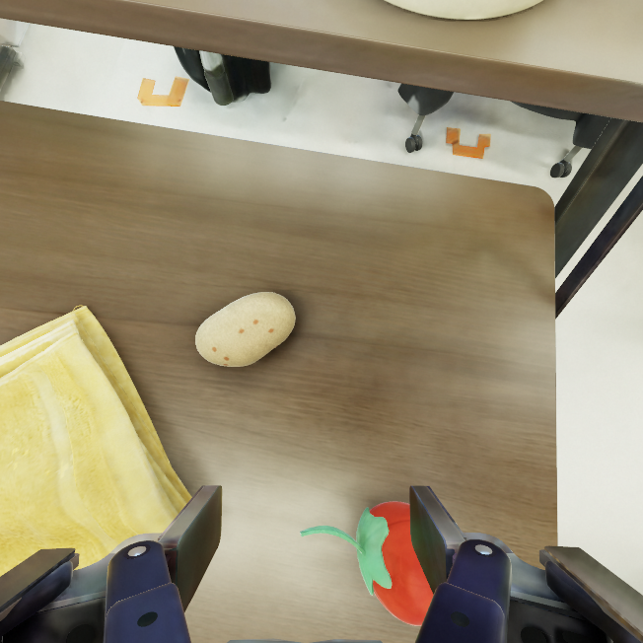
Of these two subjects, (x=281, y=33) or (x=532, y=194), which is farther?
(x=532, y=194)

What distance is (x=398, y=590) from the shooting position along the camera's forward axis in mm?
157

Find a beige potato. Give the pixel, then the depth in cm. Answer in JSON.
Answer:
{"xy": [239, 331], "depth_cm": 18.9}

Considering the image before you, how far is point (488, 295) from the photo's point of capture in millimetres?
234

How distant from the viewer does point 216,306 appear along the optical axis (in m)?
0.228

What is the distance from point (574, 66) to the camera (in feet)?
0.382

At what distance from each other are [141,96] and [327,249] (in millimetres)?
1271

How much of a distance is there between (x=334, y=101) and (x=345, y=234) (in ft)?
3.669

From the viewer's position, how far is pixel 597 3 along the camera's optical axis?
12.3cm

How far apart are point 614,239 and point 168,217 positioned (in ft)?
0.990

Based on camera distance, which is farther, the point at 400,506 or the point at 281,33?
the point at 400,506

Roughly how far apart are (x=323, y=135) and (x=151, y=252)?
1032 mm

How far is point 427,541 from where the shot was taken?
0.345 ft

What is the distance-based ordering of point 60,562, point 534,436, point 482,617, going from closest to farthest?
point 482,617 < point 60,562 < point 534,436

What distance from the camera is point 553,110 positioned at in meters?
0.830

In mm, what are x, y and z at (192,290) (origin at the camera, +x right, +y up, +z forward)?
(-92, 23, 230)

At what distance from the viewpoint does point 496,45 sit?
11.8 centimetres

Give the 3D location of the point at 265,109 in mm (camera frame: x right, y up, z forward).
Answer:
(-192, 740, 1081)
